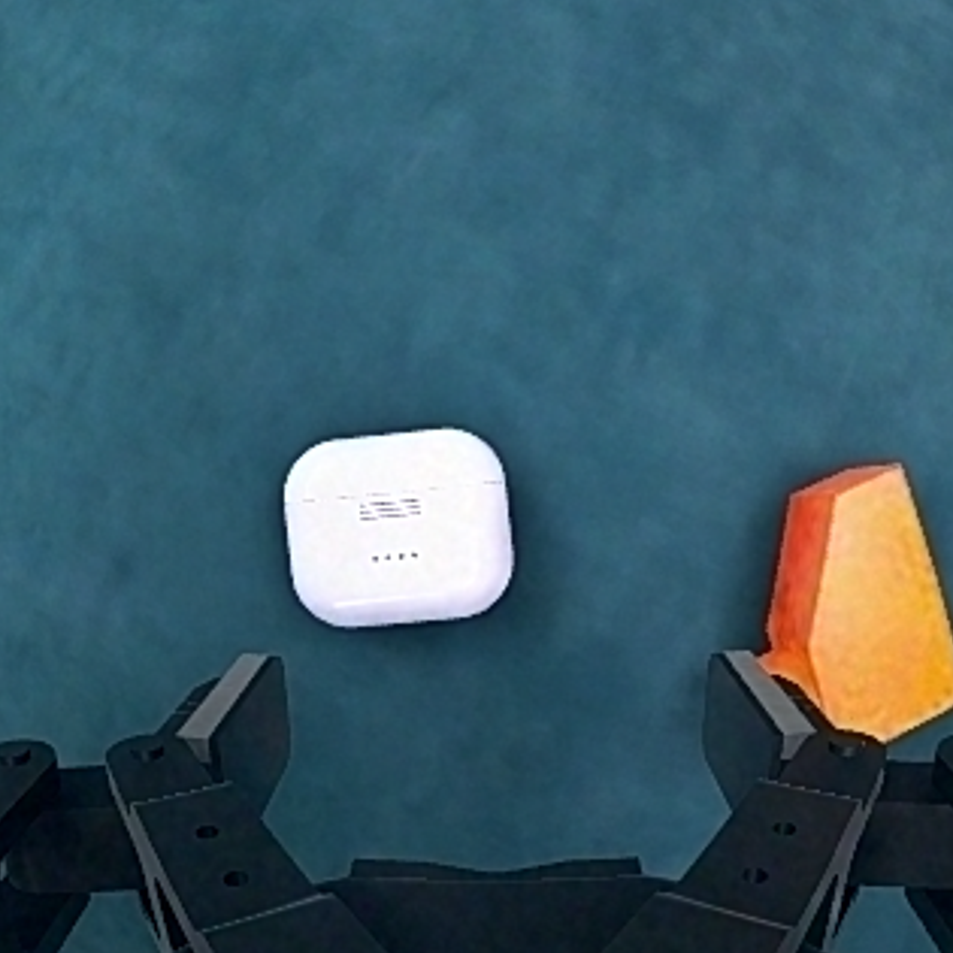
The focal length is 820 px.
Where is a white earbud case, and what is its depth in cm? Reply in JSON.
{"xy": [409, 524], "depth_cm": 18.5}
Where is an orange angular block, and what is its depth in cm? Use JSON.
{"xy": [863, 658], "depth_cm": 17.3}
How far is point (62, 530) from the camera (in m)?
0.208
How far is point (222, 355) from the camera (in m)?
0.211
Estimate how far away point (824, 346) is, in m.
0.210
